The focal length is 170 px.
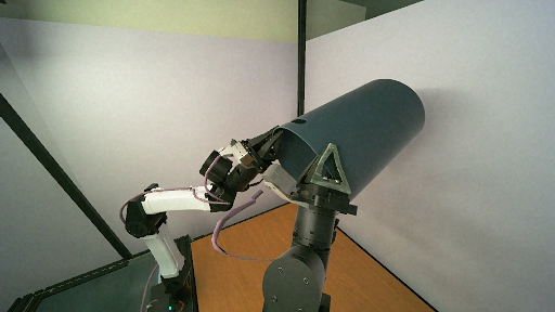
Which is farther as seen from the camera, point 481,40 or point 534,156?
point 481,40

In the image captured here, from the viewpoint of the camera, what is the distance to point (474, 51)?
412mm

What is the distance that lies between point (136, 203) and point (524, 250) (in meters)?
0.96

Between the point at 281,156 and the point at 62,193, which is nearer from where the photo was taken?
the point at 281,156

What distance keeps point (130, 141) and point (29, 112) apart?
0.25m

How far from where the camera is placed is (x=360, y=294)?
2.152 feet

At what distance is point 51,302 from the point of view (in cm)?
66.5

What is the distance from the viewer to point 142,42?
618mm

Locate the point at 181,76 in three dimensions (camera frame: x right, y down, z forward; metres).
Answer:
(-0.389, -0.323, 0.704)

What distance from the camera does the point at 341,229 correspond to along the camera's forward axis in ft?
3.16

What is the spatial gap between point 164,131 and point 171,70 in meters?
0.25

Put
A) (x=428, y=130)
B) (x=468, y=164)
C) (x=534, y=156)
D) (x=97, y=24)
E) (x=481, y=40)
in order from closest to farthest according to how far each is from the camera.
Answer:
(x=534, y=156) < (x=481, y=40) < (x=468, y=164) < (x=428, y=130) < (x=97, y=24)

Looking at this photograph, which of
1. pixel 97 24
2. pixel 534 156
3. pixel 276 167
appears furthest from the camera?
pixel 97 24

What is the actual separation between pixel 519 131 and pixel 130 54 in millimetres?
1117

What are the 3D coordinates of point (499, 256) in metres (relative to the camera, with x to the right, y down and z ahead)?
(0.576, 0.261, 0.452)

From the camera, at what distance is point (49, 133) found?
580 mm

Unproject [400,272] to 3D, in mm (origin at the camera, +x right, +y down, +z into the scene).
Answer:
(502, 476, 709)

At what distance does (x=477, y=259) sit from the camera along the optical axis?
491 mm

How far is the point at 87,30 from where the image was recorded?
0.55m

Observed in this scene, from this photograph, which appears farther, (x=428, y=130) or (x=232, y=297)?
(x=232, y=297)

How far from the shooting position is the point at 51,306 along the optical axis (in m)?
0.66

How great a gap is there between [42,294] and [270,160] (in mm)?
1089

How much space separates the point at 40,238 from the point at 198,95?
80.2 cm
